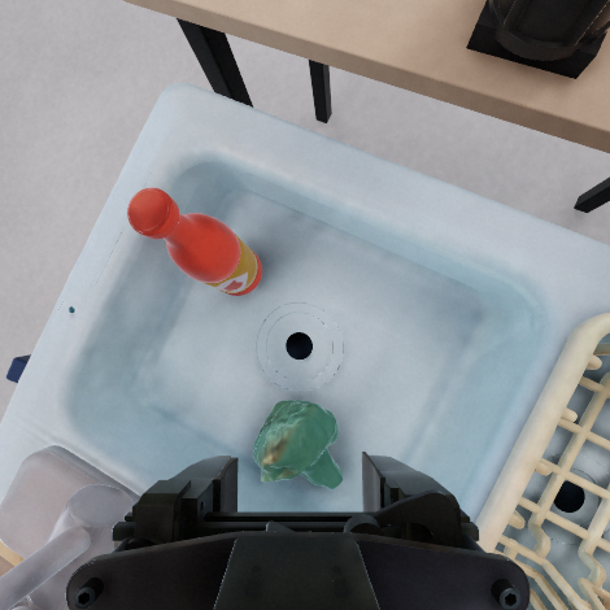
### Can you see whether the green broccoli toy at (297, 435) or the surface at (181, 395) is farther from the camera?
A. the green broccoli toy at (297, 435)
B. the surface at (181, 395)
B

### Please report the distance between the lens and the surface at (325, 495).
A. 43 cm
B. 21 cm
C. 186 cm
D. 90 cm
B

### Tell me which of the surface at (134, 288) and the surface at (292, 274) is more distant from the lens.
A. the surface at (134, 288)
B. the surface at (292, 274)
B

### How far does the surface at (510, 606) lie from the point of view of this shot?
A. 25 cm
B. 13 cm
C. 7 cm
C

